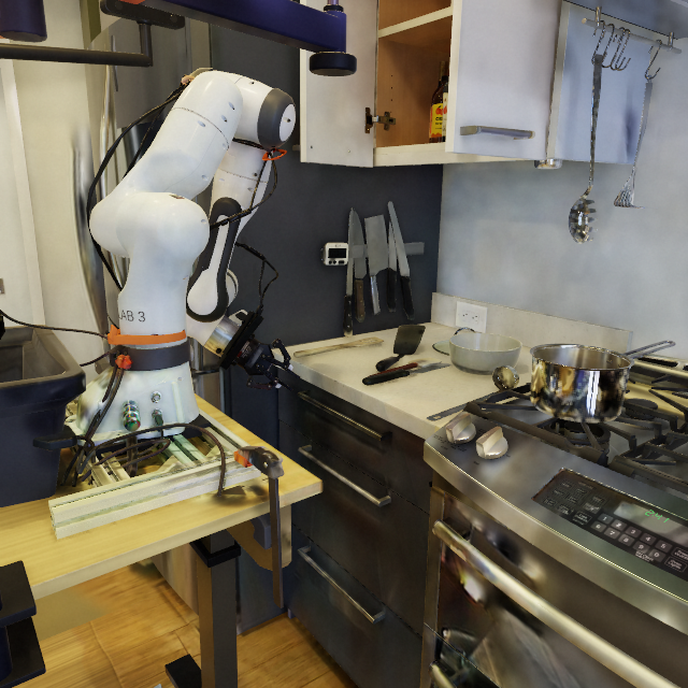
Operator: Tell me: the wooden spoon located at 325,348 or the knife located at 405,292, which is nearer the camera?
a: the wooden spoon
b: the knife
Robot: a
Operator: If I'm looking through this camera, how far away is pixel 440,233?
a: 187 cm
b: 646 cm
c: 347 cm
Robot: a
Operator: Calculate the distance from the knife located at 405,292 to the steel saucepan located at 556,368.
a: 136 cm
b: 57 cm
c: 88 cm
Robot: c
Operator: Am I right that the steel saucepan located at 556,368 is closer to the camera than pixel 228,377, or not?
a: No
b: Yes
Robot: b
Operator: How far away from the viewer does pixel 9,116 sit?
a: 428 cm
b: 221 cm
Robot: b
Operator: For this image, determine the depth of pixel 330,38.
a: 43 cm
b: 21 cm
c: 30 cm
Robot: a
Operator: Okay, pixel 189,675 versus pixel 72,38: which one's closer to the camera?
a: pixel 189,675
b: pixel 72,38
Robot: a
